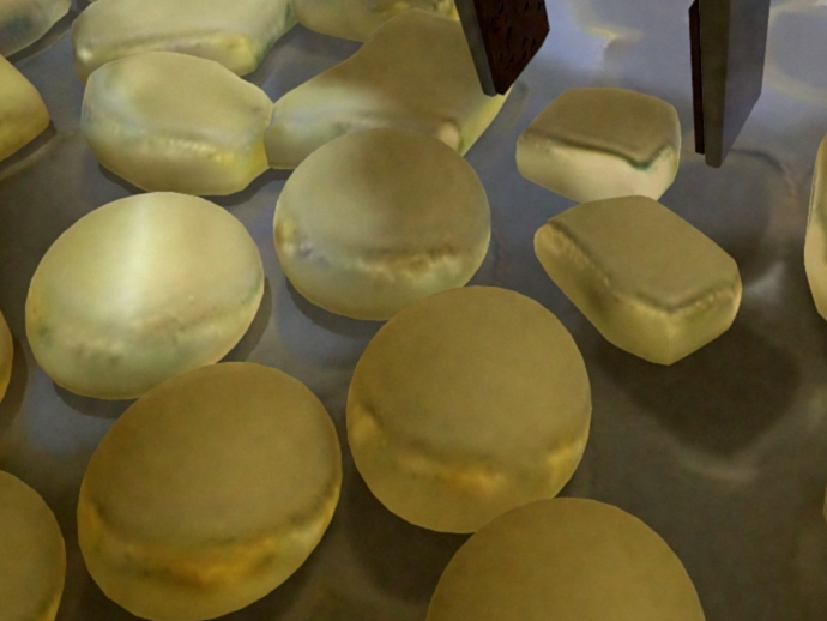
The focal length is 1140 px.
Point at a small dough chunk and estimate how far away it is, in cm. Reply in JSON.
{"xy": [633, 139], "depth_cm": 27.7}
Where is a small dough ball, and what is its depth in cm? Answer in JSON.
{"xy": [140, 305], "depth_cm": 24.1}
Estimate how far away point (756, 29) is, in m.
0.254
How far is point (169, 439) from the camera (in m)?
0.210
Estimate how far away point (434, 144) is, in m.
0.272
